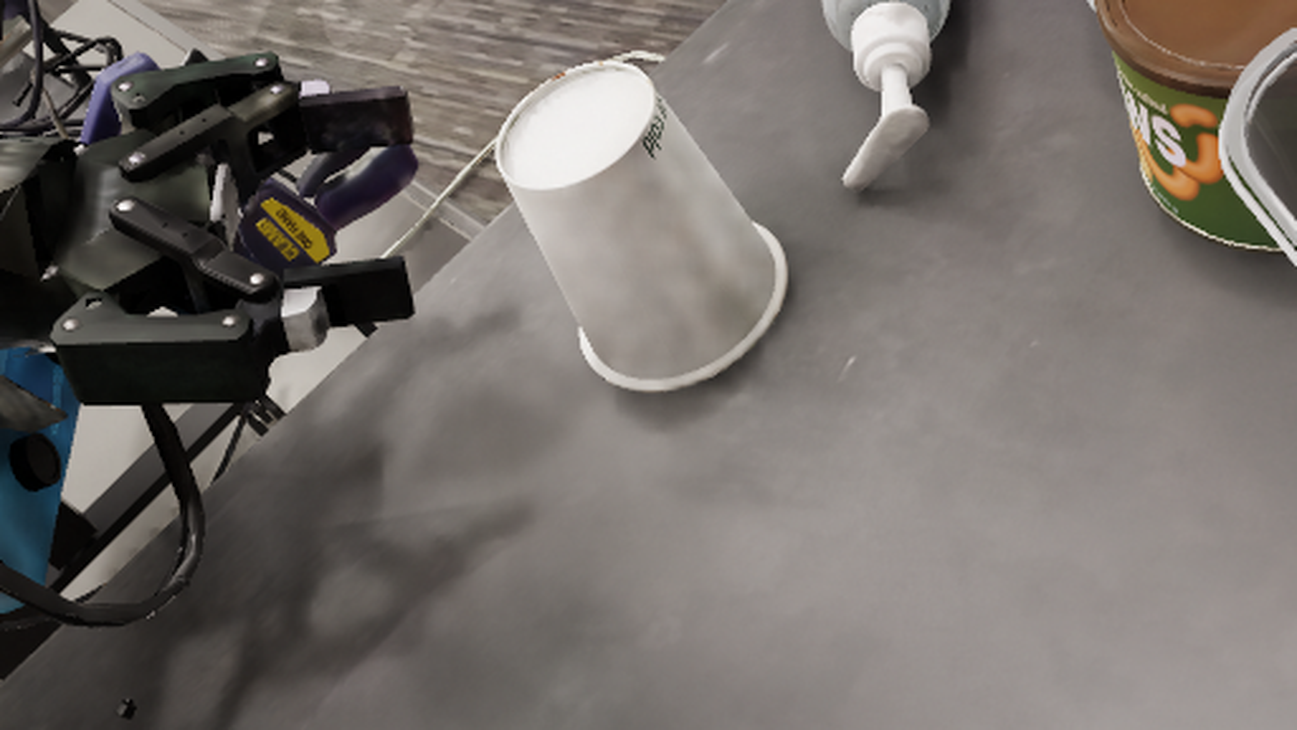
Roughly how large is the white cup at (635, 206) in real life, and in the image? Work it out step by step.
Real span ≈ 11.3 cm
Edges: (567, 71), (718, 372)
Apparent span = √((718 - 567)² + (372 - 71)²) = 337 px
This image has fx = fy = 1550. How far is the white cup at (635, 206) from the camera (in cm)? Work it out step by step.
Distance = focal length · real span / apparent span = 1550 · 11.3 / 337 = 52.0 cm
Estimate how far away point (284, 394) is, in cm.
201.1
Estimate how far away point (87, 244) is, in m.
0.49
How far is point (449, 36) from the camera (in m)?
2.38
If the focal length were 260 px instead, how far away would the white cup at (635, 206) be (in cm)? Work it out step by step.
Distance = focal length · real span / apparent span = 260 · 11.3 / 337 = 8.7 cm
